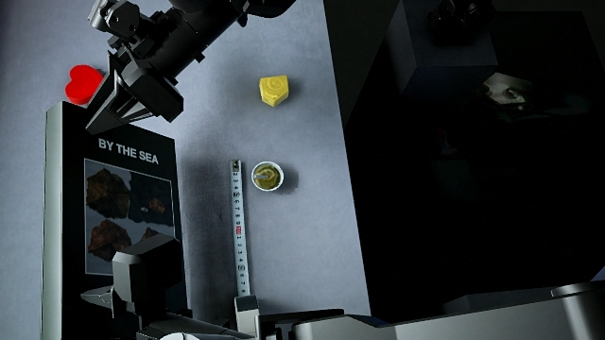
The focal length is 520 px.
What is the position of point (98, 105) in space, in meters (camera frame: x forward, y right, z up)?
(0.605, -0.235, 0.075)

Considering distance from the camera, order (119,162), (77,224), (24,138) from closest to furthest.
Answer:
(77,224), (119,162), (24,138)

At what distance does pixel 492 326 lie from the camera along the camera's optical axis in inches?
13.16

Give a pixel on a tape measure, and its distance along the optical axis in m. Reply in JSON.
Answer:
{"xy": [244, 306], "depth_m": 0.607}

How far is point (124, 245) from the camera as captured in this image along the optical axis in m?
0.560

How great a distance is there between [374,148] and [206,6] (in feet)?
2.150

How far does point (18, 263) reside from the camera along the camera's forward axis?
25.51 inches

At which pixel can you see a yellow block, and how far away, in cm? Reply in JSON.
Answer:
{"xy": [267, 88], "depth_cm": 76.6}

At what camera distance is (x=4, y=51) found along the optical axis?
757 millimetres

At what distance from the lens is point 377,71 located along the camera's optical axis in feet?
3.418

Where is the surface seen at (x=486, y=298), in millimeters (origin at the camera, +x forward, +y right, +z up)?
(705, 247, -173)

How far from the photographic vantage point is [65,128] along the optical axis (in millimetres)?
548

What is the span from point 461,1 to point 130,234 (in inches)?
21.10

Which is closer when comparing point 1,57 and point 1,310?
point 1,310

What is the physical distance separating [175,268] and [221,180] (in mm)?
273

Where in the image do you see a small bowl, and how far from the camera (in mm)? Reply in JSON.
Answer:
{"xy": [262, 180], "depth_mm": 711}

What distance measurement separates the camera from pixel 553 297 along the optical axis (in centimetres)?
32.3

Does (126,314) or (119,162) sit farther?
(119,162)

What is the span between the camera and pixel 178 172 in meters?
0.719

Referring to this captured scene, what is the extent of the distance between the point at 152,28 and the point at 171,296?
29.3 cm
